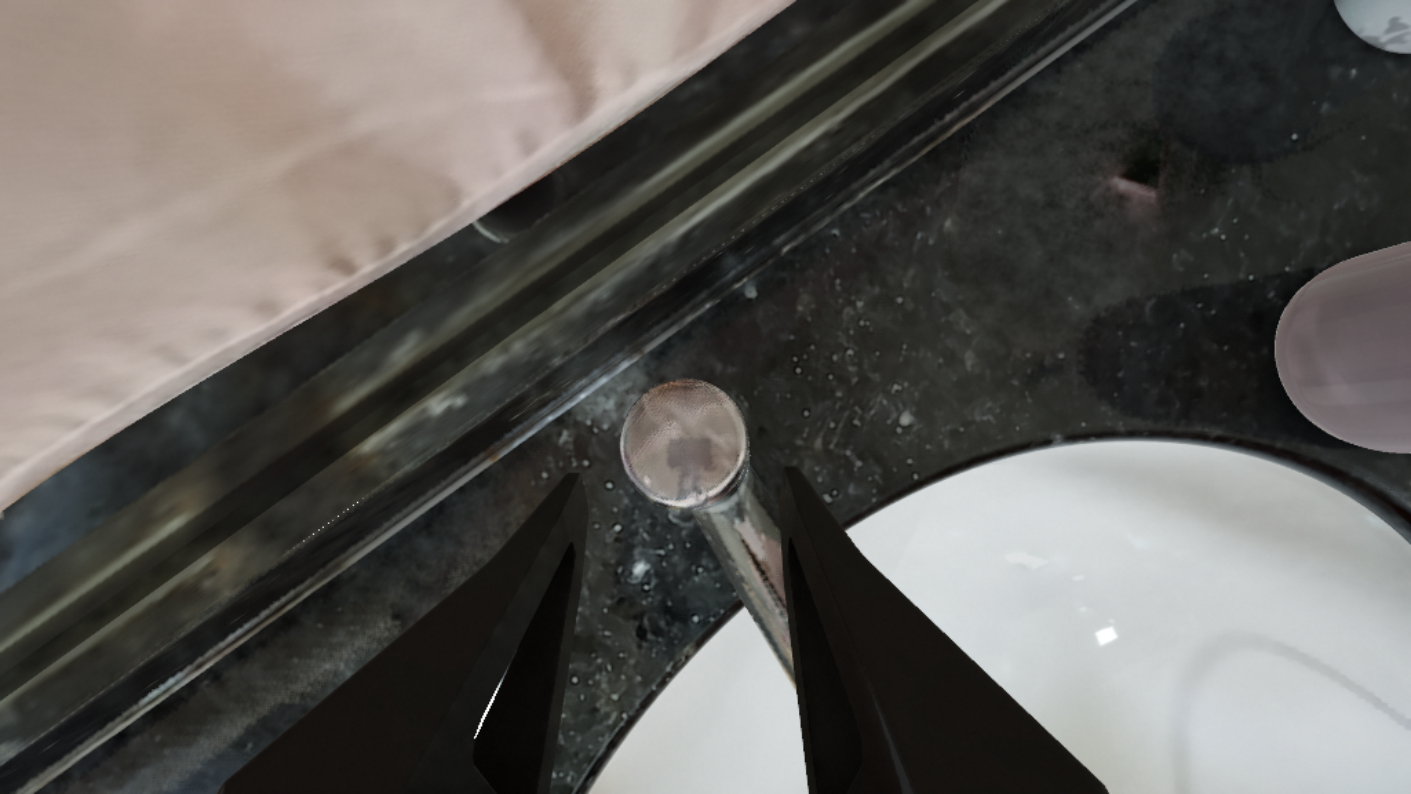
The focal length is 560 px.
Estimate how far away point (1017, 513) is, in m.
0.327
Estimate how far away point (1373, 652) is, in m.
0.250
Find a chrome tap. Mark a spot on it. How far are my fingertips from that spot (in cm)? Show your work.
Where the fingertips would meet: at (682, 489), depth ≈ 12.8 cm
Chrome tap: at (685, 447), depth ≈ 13.3 cm
Forward = object depth - fingertip depth = 13.3 - 12.8 = 0.5 cm
Right of the fingertips ≈ 0.1 cm
Down from the fingertips ≈ -0.9 cm
Straight-line distance = sqrt(forward^2 + right^2 + down^2) = sqrt(0.5^2 + 0.1^2 + (-0.9)^2) = 1.0 cm
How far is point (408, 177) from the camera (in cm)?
7.2
